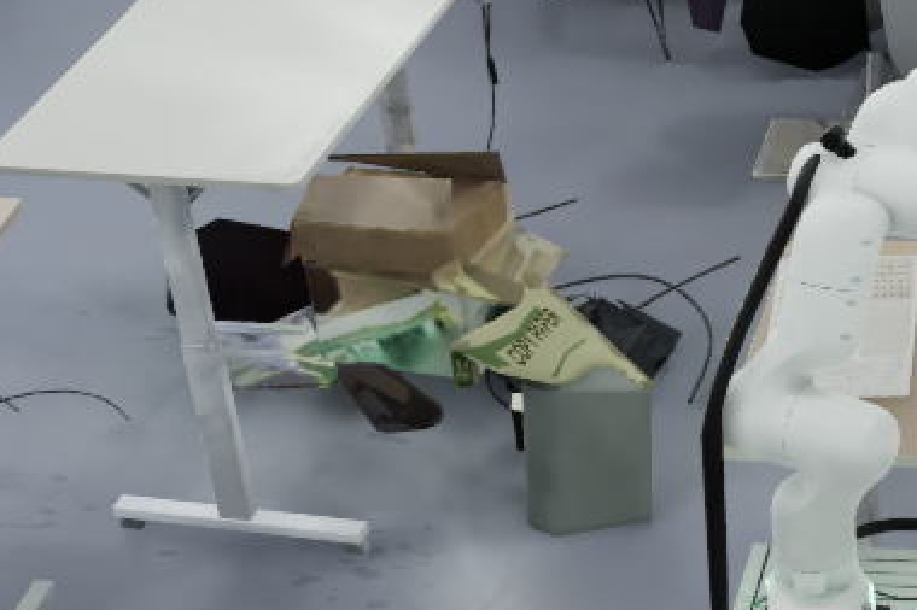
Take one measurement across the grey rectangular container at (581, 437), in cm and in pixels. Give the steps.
Real size ≈ 47.2 cm
Edge pixels: (514, 308), (628, 525)
Apparent size = √((628 − 514)² + (525 − 308)²) = 245 px
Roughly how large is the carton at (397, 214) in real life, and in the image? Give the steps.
Real size ≈ 45.7 cm
Edge pixels: (294, 214), (514, 214)
Apparent size = 514 − 294 = 220 px
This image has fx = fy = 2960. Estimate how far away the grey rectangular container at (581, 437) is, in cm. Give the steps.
Depth = focal length × real size / apparent size = 2960 × 47.2 / 245 = 570.3 cm
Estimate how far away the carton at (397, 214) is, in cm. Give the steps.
Depth = focal length × real size / apparent size = 2960 × 45.7 / 220 = 614.9 cm
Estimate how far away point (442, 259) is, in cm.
605.1
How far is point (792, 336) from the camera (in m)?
3.819
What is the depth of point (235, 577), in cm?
571.4
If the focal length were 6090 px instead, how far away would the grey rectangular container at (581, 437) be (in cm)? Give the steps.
Depth = focal length × real size / apparent size = 6090 × 47.2 / 245 = 1173.3 cm
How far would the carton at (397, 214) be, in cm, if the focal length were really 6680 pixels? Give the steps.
Depth = focal length × real size / apparent size = 6680 × 45.7 / 220 = 1387.6 cm
